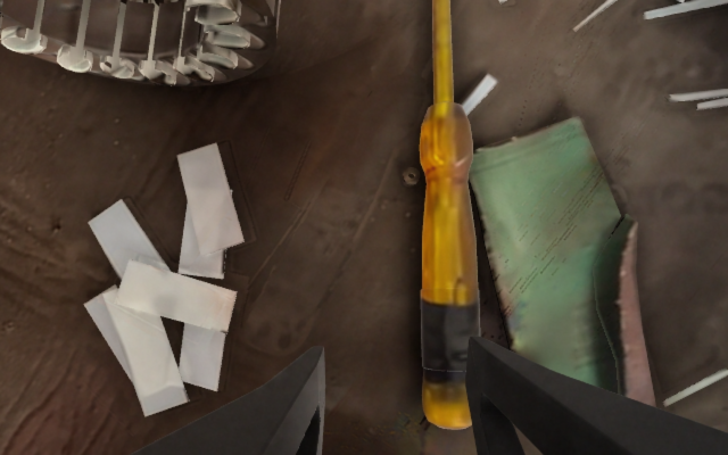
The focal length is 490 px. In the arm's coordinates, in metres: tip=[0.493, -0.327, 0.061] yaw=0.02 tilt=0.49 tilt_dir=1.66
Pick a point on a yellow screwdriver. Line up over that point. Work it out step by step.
Yellow screwdriver: at (441, 294)
Going straight down, the gripper lands at: (391, 348)
Gap right in the image ~ 0.014 m
Gap up in the image ~ 0.017 m
Image right, in the arm's axes = (cos(yaw), sin(yaw)) = (cos(0.02), sin(0.02)) = (1.000, 0.020)
Image up, in the arm's axes = (-sin(yaw), cos(yaw)) = (-0.020, 1.000)
Move = gap right * image right + gap up * image up = 0.014 * (1.000, 0.020) + 0.017 * (-0.020, 1.000) = (0.014, 0.017) m
New position = tip + move = (0.493, -0.327) + (0.014, 0.017) = (0.507, -0.310) m
Length of the move = sqrt(0.014**2 + 0.017**2) = 0.022 m
Lined up already (within 0.02 m)? 0.022 >= 0.02, so no
